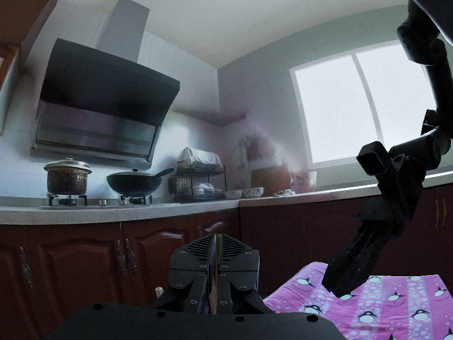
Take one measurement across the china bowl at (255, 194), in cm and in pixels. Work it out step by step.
Actual span ≈ 15.5 cm
Edges: (244, 194), (263, 192)
Span in the image = √((263 - 244)² + (194 - 192)²) = 19 px
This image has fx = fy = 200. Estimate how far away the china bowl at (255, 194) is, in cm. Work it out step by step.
Depth = focal length × actual span / span in the image = 200 × 15.5 / 19 = 163.2 cm
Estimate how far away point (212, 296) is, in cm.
18.6
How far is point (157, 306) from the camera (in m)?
0.072
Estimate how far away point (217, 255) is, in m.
0.178
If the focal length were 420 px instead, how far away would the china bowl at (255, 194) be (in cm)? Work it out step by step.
Depth = focal length × actual span / span in the image = 420 × 15.5 / 19 = 342.6 cm
